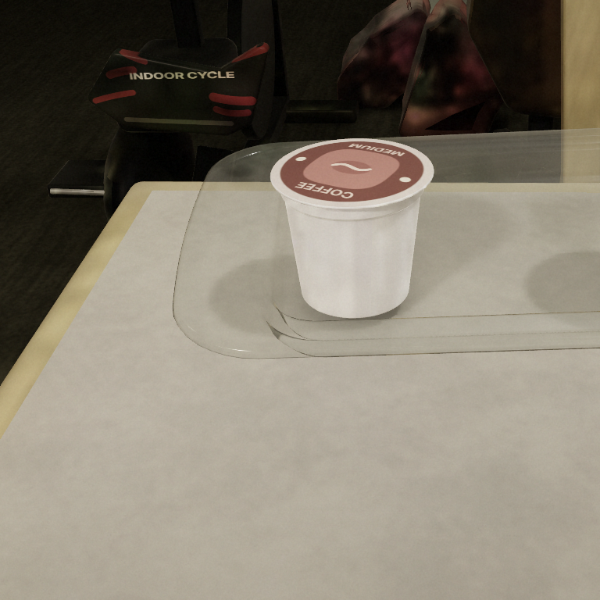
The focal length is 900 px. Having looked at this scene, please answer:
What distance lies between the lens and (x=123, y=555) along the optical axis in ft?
0.71

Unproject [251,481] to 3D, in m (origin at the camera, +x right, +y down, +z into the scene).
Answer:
(-0.013, 0.047, 0.235)

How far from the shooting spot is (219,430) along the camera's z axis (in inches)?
9.98

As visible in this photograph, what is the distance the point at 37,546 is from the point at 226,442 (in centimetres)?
5.6

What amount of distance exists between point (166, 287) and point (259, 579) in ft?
0.45

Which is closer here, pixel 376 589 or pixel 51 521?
pixel 376 589

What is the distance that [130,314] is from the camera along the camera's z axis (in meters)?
0.31

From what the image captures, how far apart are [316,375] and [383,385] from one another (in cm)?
2.1

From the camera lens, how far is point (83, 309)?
1.021 feet

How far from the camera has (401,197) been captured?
0.26m

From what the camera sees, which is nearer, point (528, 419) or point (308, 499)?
point (308, 499)

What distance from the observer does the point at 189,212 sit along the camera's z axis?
0.37 m

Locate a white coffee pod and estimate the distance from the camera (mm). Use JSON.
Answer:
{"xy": [358, 215], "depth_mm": 263}

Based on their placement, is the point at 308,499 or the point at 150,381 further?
the point at 150,381

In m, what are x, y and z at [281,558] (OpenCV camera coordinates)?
(-0.004, 0.061, 0.213)

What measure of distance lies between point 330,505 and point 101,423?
0.244 ft

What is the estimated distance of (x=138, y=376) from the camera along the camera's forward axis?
277mm

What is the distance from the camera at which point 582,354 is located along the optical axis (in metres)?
0.27
